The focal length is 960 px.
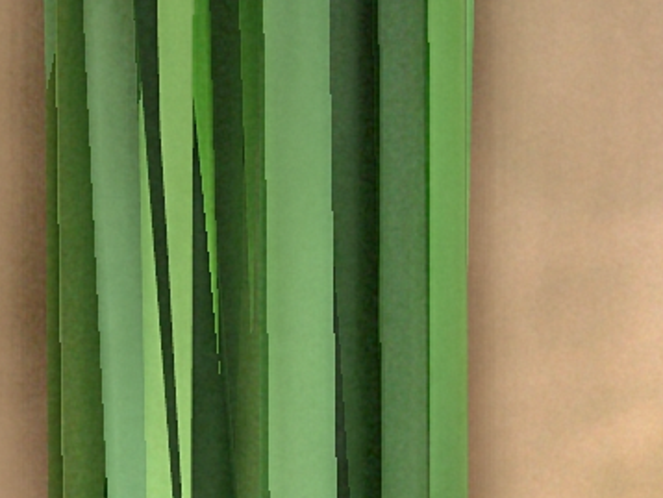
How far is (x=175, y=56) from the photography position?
0.258ft

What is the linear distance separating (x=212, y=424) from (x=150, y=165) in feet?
0.073

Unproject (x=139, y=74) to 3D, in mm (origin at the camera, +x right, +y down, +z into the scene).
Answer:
(-17, -15, 81)

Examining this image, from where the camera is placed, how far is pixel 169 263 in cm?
8.0

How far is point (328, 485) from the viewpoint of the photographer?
82 mm

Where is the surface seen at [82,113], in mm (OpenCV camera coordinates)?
(-23, -12, 85)

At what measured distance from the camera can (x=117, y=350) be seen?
8.2cm

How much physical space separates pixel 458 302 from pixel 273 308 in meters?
0.018

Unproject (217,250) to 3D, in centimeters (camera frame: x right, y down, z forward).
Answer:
(-1.0, 0.0, 8.2)

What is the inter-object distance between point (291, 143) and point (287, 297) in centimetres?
1.3

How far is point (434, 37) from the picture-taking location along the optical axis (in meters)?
0.085

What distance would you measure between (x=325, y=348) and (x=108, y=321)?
0.019 meters

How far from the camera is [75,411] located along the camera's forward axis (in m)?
0.087

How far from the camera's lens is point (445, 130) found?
0.086 m

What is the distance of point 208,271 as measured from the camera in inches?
3.22

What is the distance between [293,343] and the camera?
8.0cm
